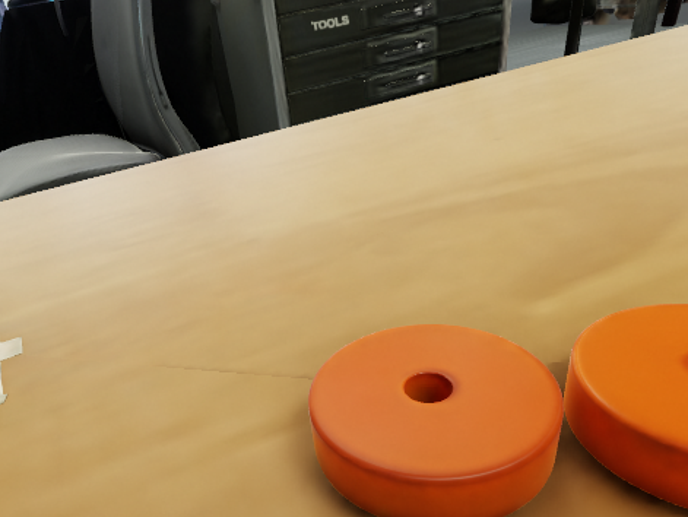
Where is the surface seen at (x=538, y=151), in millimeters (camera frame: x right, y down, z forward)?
(69, -36, 214)

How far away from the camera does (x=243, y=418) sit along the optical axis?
0.091m

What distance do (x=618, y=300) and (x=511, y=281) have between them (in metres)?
0.022

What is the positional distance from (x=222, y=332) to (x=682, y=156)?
15.9 centimetres

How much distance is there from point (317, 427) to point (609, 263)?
0.293 feet

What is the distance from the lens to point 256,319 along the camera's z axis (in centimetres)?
12.3

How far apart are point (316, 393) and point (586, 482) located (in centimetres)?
4.0

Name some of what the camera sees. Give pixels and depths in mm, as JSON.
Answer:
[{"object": "orange disc", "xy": [381, 428], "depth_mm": 71}]

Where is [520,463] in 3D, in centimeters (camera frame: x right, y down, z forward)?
(2.2, 2.6, 6.5)

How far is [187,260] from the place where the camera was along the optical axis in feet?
0.521

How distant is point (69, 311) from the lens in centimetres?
13.6

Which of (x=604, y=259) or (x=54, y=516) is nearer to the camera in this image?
(x=54, y=516)

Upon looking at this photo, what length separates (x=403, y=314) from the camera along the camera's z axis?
0.119m

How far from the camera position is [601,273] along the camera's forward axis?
12.7 centimetres

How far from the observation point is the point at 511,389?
77 mm

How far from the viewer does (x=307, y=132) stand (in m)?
0.295

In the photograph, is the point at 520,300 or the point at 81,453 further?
the point at 520,300

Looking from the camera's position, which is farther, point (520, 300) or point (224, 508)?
point (520, 300)
